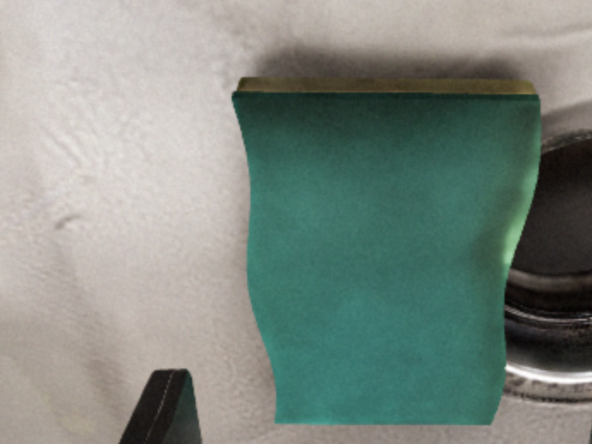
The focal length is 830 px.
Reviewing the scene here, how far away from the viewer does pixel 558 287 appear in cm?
29.3

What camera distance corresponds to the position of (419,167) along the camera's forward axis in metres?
0.202

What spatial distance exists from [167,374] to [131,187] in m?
0.085

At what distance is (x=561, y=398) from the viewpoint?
0.268 metres

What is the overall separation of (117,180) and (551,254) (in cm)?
15.6

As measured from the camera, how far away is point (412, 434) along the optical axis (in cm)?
28.1

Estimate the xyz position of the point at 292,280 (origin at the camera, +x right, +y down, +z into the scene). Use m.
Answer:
(-0.001, 0.016, 0.226)

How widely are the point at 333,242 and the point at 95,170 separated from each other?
66mm

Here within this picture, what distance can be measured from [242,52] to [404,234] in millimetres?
60

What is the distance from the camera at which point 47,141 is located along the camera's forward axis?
0.224 m

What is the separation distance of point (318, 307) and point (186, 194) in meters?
0.047

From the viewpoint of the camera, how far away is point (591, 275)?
293 millimetres

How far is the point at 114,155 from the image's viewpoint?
22.5 centimetres

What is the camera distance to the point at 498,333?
9.17 inches

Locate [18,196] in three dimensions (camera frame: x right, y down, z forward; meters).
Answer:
(-0.074, -0.006, 0.234)

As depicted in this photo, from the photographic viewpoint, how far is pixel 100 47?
208mm

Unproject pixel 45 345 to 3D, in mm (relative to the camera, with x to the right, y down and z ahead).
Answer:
(-78, 39, 266)

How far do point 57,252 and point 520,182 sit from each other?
13.1cm
